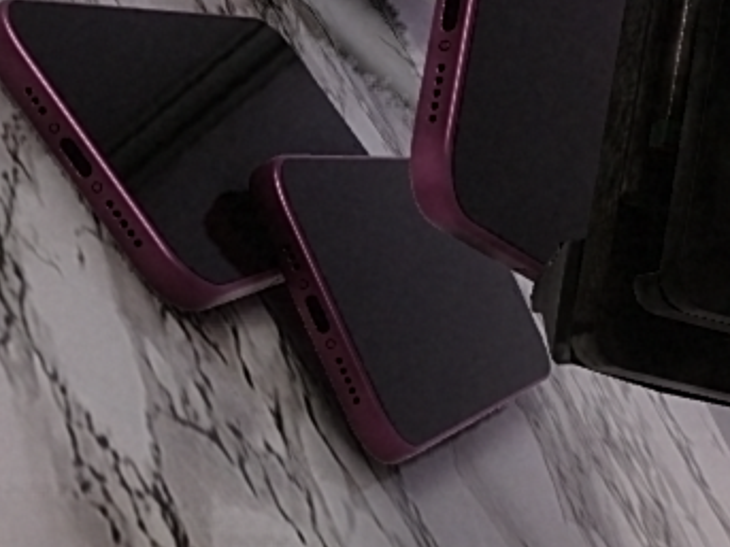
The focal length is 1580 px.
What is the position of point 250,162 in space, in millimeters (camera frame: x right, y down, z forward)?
(-26, -25, 362)

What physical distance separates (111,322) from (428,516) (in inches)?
3.81

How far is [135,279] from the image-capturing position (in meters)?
0.303

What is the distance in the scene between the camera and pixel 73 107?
1.006 feet

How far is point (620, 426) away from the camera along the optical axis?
1.760 feet

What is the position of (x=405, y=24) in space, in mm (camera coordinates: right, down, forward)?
(17, -103, 659)

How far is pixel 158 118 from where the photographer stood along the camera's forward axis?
33.6 cm

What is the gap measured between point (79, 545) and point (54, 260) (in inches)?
2.56

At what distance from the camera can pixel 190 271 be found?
0.996 ft

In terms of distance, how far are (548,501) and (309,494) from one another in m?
0.132

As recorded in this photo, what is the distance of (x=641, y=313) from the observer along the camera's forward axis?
0.775 ft

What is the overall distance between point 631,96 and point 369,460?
0.126 m

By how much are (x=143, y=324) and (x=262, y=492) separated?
0.038 m

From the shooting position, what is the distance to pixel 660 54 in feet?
0.773

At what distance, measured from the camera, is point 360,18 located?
59.8cm

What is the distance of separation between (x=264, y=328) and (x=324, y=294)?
15 mm

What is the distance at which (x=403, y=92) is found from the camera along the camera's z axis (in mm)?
580

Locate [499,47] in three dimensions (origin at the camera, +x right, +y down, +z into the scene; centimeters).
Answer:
(2.4, -4.0, 28.0)
